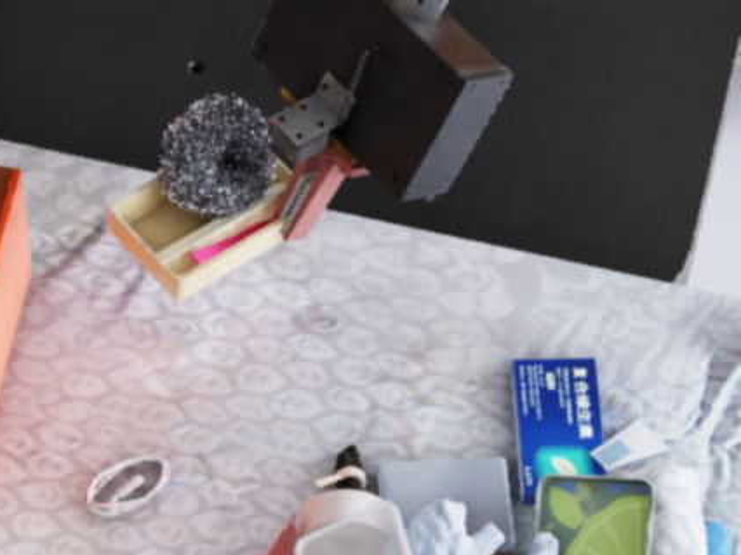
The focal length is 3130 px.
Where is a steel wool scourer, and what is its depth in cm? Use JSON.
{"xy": [192, 181], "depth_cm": 184.7}
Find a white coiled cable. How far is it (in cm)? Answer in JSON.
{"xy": [113, 468], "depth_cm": 191.4}
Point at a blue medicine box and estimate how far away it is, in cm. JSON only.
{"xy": [573, 432], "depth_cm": 192.6}
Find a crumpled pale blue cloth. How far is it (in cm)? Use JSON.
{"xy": [439, 528], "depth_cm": 182.8}
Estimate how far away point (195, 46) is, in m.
2.26
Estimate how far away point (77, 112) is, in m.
2.22
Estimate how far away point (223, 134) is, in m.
1.85
